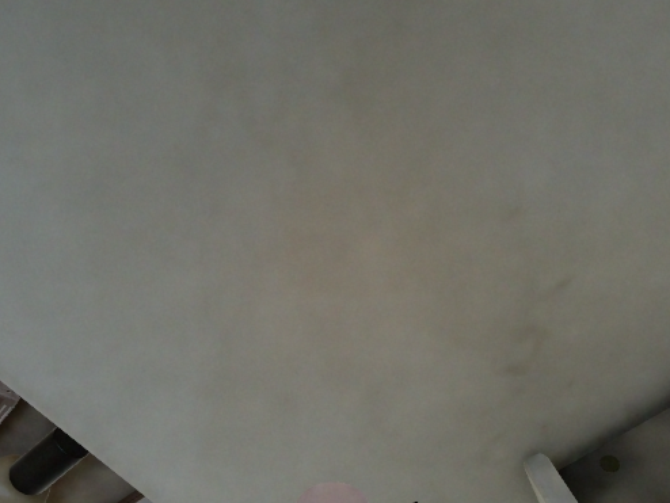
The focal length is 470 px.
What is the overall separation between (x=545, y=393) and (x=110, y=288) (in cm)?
20.6

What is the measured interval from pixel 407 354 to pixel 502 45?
4.75 inches

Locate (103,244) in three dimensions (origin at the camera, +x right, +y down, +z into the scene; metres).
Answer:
(-0.071, -0.002, 0.147)

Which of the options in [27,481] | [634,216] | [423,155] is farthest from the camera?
[27,481]

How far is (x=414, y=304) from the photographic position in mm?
188

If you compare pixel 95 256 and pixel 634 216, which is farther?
pixel 634 216

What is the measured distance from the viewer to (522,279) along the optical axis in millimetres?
198

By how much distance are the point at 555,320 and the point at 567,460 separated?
0.358ft

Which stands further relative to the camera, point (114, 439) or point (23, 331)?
point (114, 439)

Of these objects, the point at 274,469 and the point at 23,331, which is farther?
the point at 274,469

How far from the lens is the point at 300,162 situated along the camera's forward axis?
15.3 centimetres

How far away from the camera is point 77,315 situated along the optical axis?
0.507 feet

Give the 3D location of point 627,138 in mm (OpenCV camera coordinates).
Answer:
(112, -43, 182)

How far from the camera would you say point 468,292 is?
7.59 inches

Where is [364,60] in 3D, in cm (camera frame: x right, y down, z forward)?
(0.9, -5.7, 14.5)

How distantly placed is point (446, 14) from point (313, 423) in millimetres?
162

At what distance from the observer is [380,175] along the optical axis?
0.162m

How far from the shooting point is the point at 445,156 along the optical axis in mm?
165

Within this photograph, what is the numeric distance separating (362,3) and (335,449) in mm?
177

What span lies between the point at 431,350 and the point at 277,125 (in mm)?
115

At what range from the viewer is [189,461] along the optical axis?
0.630ft

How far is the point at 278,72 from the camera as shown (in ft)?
0.460

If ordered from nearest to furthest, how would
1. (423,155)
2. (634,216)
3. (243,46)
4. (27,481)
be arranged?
(243,46)
(423,155)
(634,216)
(27,481)
